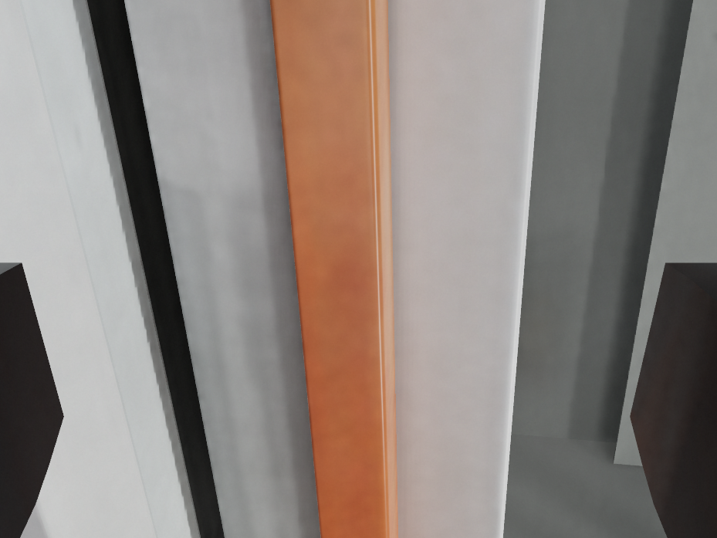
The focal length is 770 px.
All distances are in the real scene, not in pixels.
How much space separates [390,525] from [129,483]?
0.082 meters

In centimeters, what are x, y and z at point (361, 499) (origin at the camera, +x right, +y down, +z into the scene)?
(0.1, 7.0, 23.2)

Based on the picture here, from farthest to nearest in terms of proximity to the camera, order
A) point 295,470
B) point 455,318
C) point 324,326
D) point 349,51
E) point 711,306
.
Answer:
point 295,470 → point 455,318 → point 324,326 → point 349,51 → point 711,306

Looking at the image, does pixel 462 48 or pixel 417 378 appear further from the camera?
pixel 417 378

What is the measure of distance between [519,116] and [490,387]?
8.6 cm

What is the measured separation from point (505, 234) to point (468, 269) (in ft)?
0.050

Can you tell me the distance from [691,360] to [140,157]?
0.201 m

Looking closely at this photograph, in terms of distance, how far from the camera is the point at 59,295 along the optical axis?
19.3 cm

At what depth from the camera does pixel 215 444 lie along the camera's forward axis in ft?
0.869

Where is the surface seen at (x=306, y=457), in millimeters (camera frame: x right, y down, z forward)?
(-17, 64, 261)

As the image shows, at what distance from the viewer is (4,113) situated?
0.168 m

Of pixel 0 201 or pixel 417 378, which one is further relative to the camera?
pixel 417 378

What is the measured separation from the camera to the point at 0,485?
0.237 ft

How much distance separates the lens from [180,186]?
0.215 metres

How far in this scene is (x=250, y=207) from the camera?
8.45 inches

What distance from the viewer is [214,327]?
0.239 metres

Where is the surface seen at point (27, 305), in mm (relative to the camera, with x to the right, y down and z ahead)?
(-33, 4, 77)

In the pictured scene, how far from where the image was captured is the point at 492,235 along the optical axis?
0.676ft

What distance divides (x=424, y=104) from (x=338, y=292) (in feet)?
0.170

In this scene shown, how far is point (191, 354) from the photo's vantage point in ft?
0.807

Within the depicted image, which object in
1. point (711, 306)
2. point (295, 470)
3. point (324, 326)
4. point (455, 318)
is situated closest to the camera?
point (711, 306)

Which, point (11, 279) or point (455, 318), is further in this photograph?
point (455, 318)

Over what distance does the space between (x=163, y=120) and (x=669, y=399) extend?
0.538 feet
